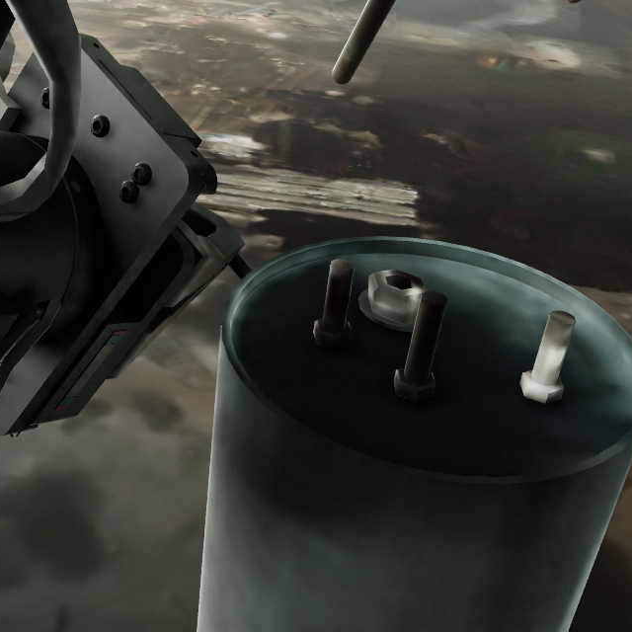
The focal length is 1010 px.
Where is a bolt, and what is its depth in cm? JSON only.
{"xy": [339, 273], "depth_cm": 21.9}
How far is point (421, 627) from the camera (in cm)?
21.1
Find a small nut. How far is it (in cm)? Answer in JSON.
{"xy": [392, 288], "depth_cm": 23.6}
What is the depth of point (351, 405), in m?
0.213
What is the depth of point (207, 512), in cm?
25.3
